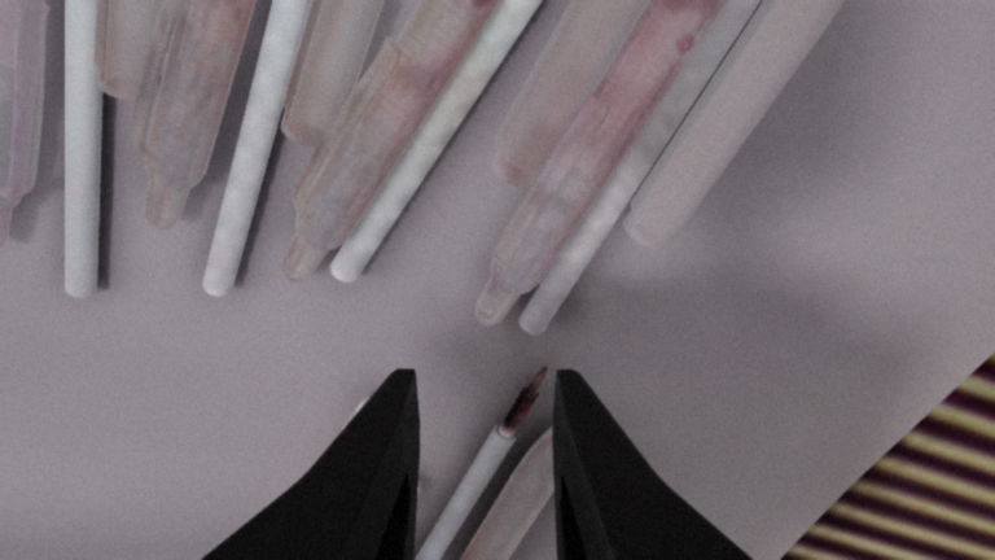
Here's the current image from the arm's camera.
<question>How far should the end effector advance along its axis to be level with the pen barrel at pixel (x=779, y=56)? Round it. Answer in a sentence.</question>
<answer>That'd be 4 centimetres.</answer>
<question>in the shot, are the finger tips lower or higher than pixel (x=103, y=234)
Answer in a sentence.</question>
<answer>The finger tips are lower in the shot.</answer>
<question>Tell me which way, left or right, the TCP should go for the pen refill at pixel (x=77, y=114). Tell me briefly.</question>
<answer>Left, I think.</answer>
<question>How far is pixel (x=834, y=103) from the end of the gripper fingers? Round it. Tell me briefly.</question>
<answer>8 centimetres, roughly.</answer>
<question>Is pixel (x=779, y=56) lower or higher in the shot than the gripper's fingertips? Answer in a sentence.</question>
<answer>Pixel (x=779, y=56) is higher in the shot.</answer>
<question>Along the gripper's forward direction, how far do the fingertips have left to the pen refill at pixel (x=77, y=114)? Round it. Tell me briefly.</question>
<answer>The pen refill at pixel (x=77, y=114): 4 centimetres.</answer>
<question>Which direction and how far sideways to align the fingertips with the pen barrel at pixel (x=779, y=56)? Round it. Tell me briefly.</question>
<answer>Roughly 5 centimetres right.</answer>
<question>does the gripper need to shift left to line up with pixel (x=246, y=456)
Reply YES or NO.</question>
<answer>YES</answer>
